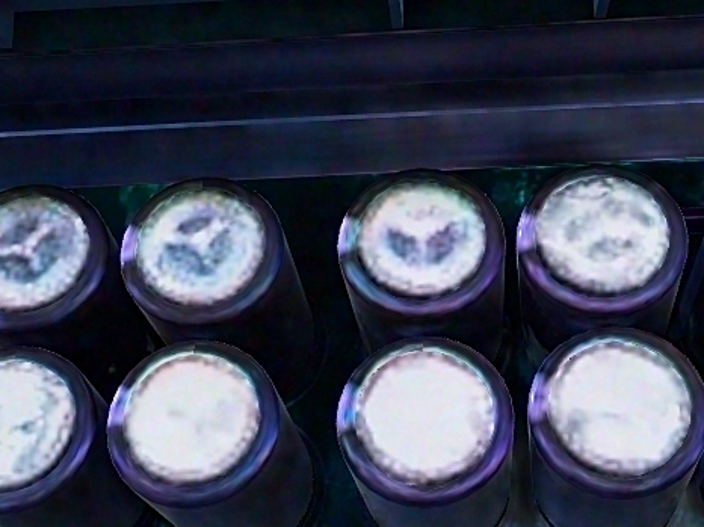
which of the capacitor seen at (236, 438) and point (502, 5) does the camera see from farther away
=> I think point (502, 5).
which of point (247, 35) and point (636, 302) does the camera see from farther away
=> I think point (247, 35).
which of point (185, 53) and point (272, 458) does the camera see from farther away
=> I think point (185, 53).
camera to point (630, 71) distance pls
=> 324 millimetres or so.
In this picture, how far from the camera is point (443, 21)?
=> Somewhere near 320 millimetres.
